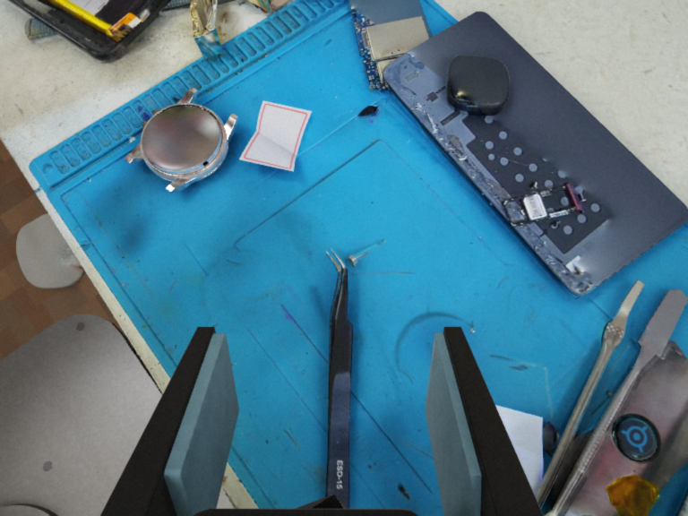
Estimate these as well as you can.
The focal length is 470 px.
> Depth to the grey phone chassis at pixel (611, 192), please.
Roughly 0.234m
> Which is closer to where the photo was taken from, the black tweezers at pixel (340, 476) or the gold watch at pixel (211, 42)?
The black tweezers
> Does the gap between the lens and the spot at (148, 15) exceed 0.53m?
No
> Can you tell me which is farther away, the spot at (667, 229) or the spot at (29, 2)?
The spot at (29, 2)
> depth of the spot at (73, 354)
Roughly 0.701m
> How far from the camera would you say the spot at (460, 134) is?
Roughly 0.245m
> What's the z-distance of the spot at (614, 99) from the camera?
Roughly 0.264m
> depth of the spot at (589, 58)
Roughly 0.273m
